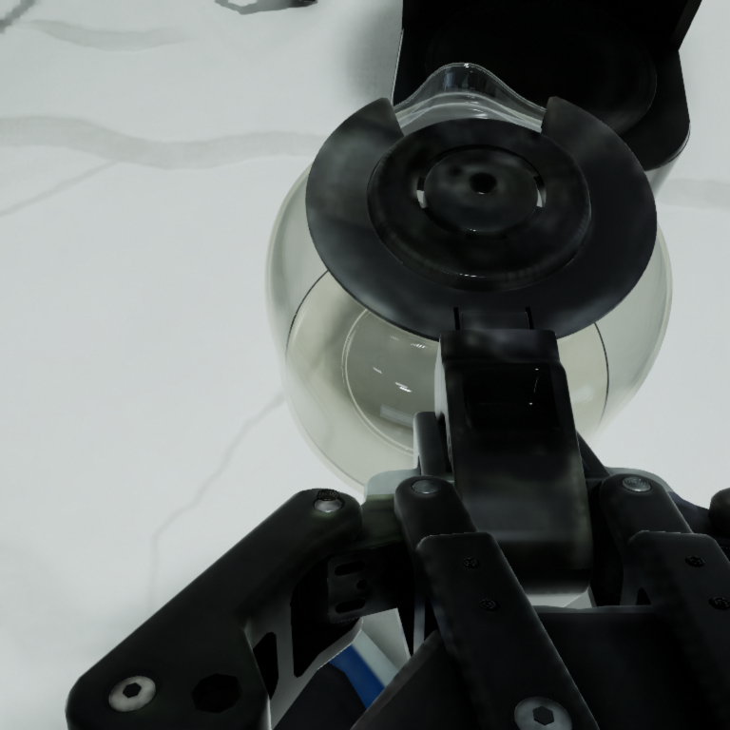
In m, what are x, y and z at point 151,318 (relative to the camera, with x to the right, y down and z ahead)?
(-0.102, -0.022, 0.313)

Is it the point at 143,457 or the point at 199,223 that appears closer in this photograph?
the point at 143,457

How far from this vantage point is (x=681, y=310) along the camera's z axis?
31.2cm

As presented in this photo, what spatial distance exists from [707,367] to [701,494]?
61 mm

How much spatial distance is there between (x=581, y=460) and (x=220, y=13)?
39.9cm

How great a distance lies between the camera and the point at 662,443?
0.28m

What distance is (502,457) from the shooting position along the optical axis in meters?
0.13

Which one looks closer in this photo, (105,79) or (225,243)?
(225,243)

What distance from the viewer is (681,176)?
1.152ft

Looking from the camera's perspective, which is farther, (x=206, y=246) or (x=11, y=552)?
(x=206, y=246)

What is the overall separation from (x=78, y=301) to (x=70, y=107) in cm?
13.7

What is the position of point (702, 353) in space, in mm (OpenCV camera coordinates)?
(155, -5, 302)

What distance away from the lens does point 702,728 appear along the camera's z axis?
7.5 centimetres

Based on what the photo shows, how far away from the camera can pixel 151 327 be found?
12.25 inches

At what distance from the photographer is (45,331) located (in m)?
0.31

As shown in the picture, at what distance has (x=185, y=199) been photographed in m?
0.35

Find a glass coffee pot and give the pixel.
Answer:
(515, 287)

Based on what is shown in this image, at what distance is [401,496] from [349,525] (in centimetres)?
1.2
